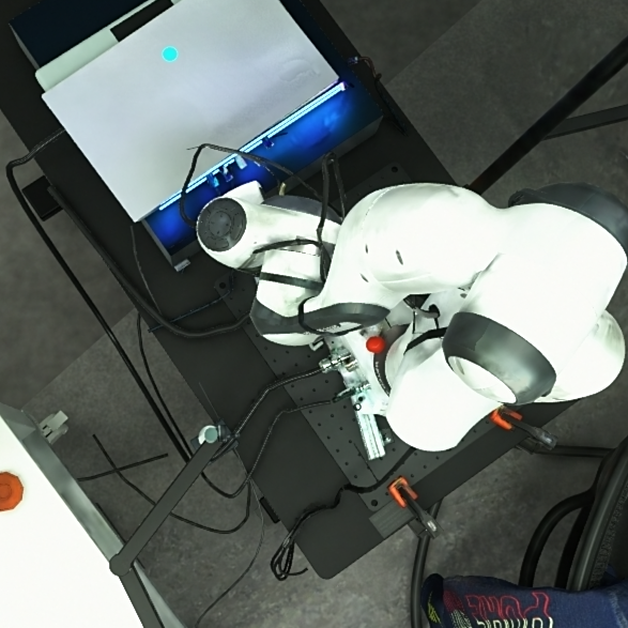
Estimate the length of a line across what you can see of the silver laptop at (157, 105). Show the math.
Actual size ≈ 39.8 cm
Edges: (83, 153), (293, 20)
Apparent size = √((293 - 83)² + (153 - 20)²) = 249 px
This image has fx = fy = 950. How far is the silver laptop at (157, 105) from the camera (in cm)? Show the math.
Distance from the camera = focal length · actual size / apparent size = 950 · 39.8 / 249 = 151.8 cm
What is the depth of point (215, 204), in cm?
116.5
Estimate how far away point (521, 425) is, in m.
1.52
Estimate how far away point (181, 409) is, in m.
2.30
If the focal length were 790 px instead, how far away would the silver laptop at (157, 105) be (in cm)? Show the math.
Distance from the camera = focal length · actual size / apparent size = 790 · 39.8 / 249 = 126.3 cm
